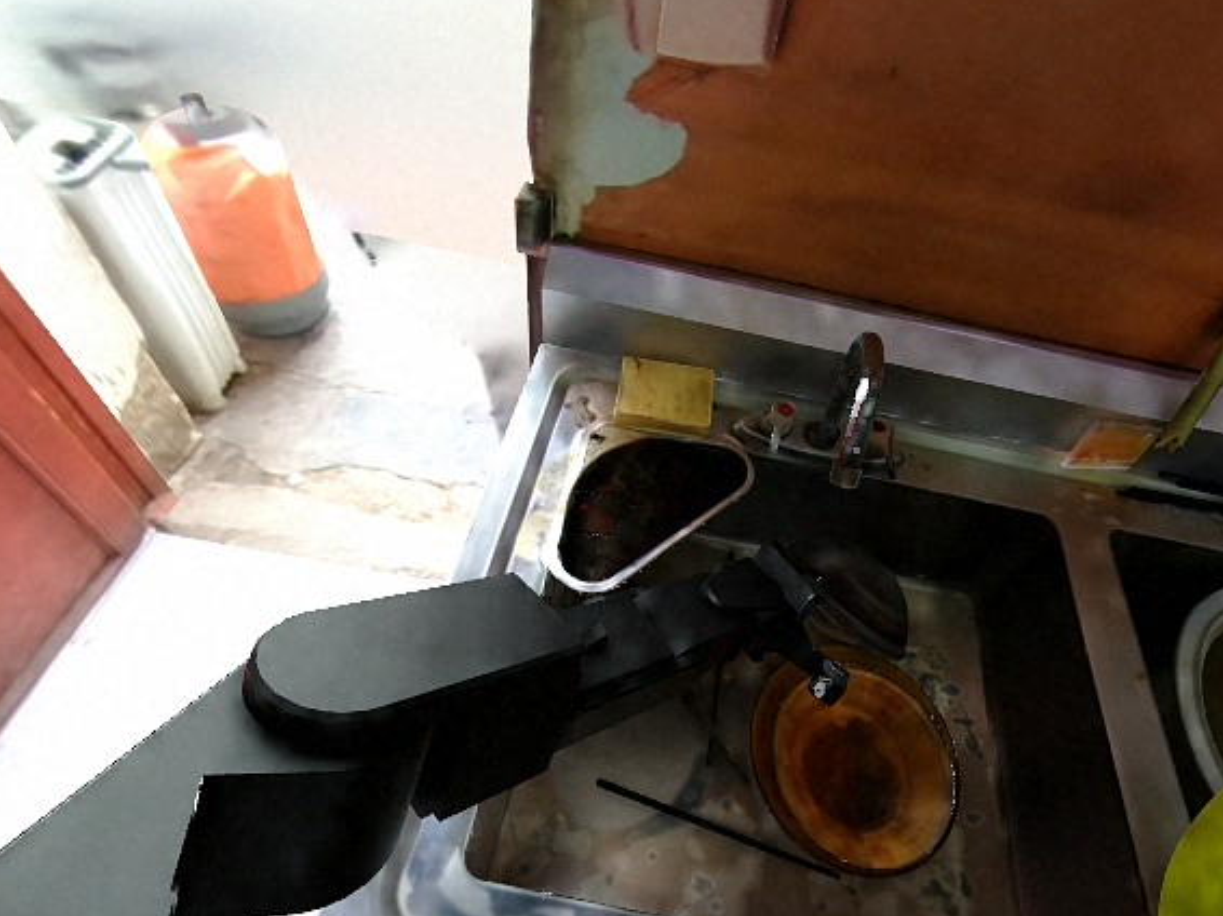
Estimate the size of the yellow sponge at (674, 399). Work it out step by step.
Real size ≈ 9.6 cm
Edges: (618, 390), (710, 405)
Apparent size = sqrt((710 - 618)^2 + (405 - 390)^2) = 93 px
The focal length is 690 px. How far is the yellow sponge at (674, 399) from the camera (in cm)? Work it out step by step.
Depth = focal length * real size / apparent size = 690 * 9.6 / 93 = 71.2 cm
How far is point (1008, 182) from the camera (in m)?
0.586
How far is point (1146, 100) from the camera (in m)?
0.522
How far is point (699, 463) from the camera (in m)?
0.726
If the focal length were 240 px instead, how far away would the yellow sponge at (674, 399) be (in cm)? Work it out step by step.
Depth = focal length * real size / apparent size = 240 * 9.6 / 93 = 24.8 cm
